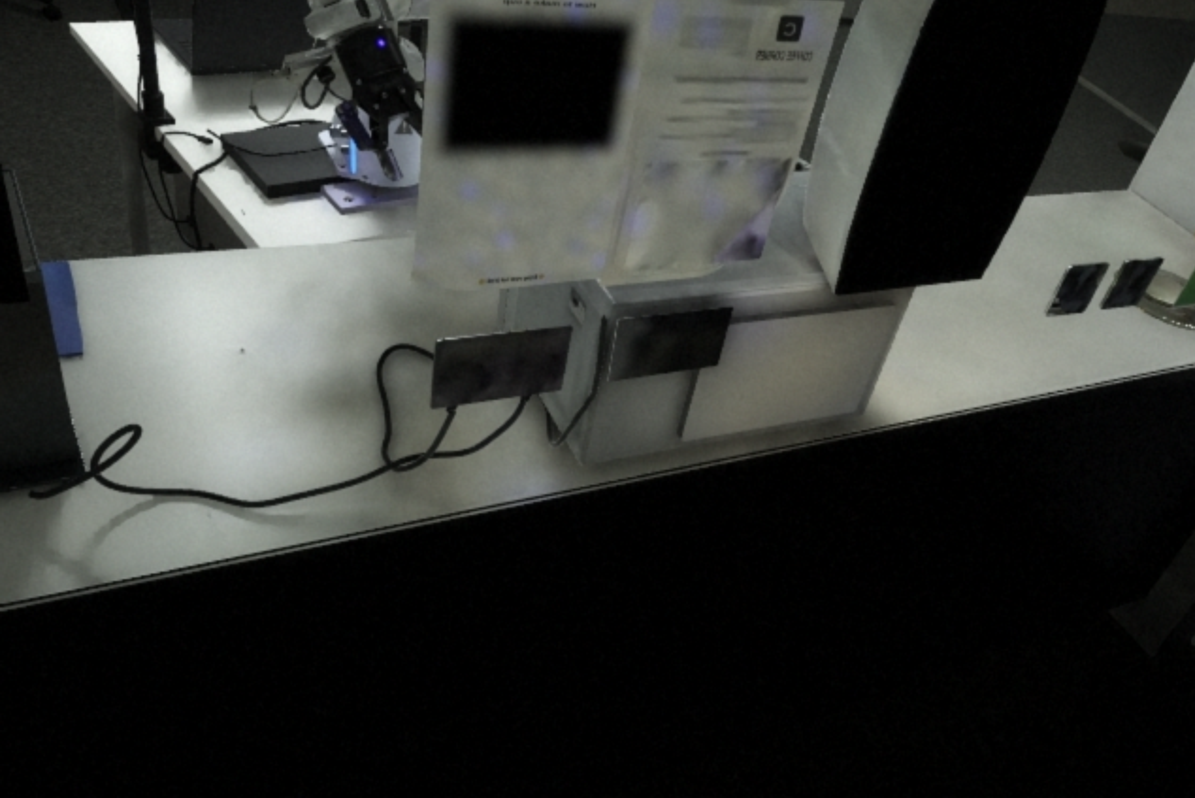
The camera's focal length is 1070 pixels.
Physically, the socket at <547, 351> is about 14cm in length.
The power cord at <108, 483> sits 109cm from the camera.
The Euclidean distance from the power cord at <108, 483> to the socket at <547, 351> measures 46cm.
